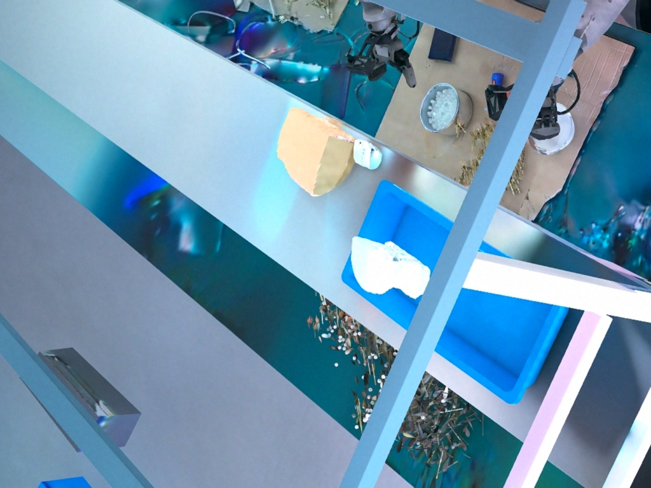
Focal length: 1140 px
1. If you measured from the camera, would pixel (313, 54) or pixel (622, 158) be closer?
pixel (622, 158)
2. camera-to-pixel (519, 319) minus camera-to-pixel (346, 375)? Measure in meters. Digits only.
-0.95
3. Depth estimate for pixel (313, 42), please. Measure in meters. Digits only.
3.30
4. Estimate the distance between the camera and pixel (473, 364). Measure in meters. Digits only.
2.04
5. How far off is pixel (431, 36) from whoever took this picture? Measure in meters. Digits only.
2.95
